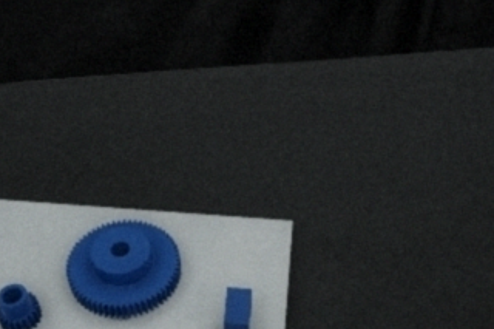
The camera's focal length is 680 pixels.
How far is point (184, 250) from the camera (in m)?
0.39
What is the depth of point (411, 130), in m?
0.45
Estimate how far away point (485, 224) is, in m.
0.39
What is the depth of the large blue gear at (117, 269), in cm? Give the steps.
True size ≈ 6.2 cm
Opposite edges: (66, 269), (180, 269)
Size in pixels = 180 − 66 = 114 px
Distance from the camera = focal length × true size ÷ size in pixels = 680 × 6.2 ÷ 114 = 37.0 cm
